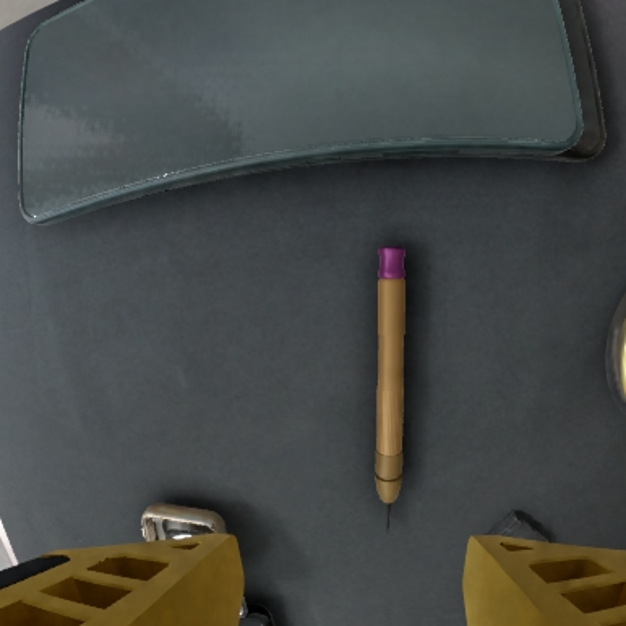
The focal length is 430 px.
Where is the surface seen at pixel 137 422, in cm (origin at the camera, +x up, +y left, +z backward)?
(-3.8, 6.5, -14.4)

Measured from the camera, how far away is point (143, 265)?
0.135m

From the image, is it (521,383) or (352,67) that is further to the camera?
(521,383)

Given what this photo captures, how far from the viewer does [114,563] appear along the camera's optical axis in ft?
0.179

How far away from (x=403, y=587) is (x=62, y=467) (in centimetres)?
15.1

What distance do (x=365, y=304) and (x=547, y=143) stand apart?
71 mm

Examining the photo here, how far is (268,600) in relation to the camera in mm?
148

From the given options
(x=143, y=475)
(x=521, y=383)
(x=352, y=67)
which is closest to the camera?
(x=352, y=67)

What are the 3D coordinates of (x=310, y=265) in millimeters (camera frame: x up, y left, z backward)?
(14, 1, -128)

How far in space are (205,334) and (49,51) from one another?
0.119 meters

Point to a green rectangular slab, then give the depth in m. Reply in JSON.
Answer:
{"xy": [265, 90], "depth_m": 0.106}

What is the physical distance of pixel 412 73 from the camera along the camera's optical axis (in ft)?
0.328

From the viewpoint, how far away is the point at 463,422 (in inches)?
5.06

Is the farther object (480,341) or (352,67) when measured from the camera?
(480,341)

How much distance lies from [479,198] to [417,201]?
0.062 ft

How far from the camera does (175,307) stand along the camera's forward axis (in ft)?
0.445

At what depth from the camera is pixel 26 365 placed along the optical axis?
14.8 centimetres

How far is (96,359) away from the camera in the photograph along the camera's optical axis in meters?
0.142
